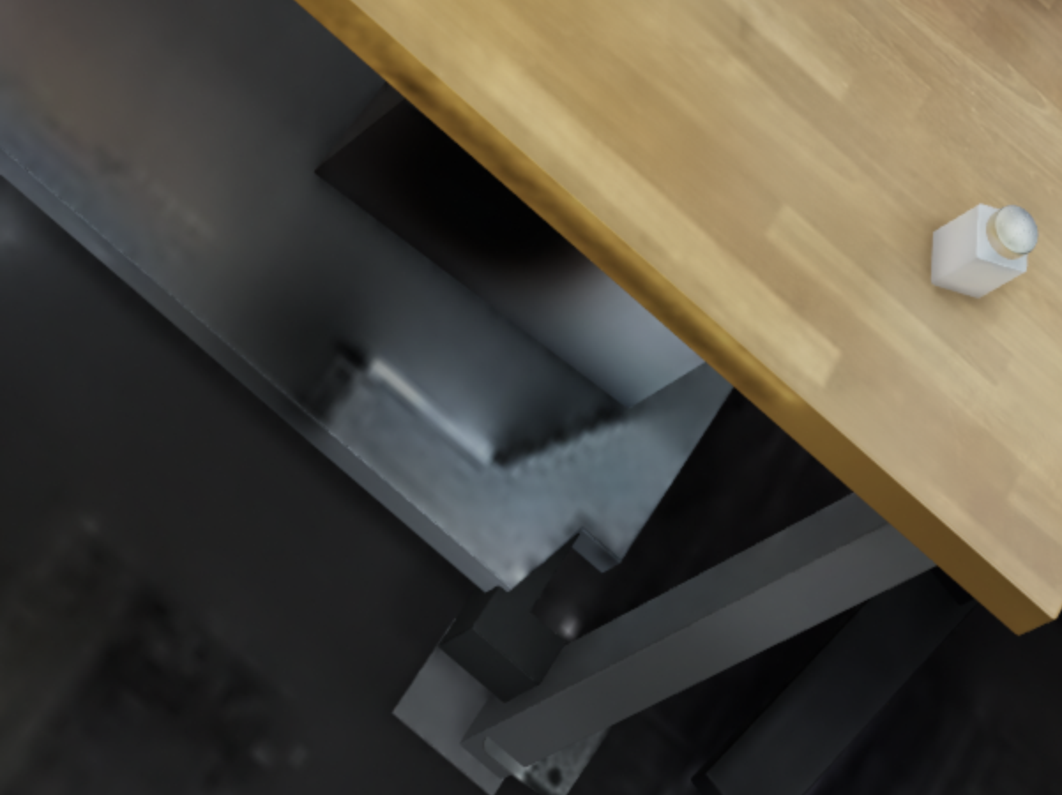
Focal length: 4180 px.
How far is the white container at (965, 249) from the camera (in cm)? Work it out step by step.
Real span ≈ 4.7 cm
Edge pixels: (962, 215), (1001, 284)
Span in the image = √((1001 - 962)² + (284 - 215)²) = 79 px
Depth = focal length × real span / span in the image = 4180 × 4.7 / 79 = 248.7 cm
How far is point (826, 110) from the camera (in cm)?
245.2
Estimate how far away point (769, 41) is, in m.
2.449
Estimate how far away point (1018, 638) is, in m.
3.297
